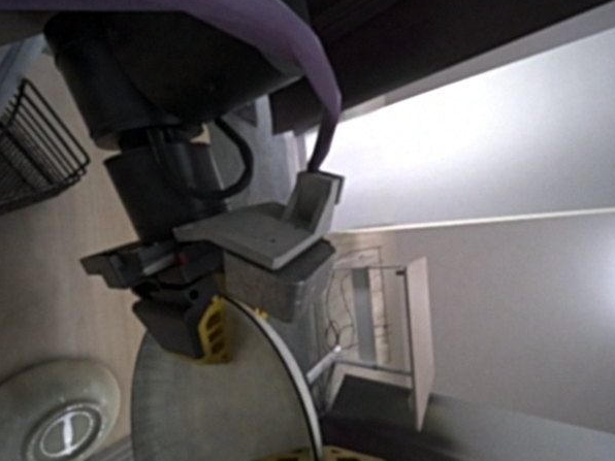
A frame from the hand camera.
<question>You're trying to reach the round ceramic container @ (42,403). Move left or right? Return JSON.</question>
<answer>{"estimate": "left"}</answer>
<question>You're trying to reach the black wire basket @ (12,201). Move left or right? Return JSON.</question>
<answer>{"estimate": "left"}</answer>
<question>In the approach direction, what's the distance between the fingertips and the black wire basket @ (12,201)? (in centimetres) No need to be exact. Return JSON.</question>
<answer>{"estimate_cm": 5}</answer>
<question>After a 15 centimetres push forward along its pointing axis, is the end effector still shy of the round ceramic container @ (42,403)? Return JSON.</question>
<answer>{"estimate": false}</answer>
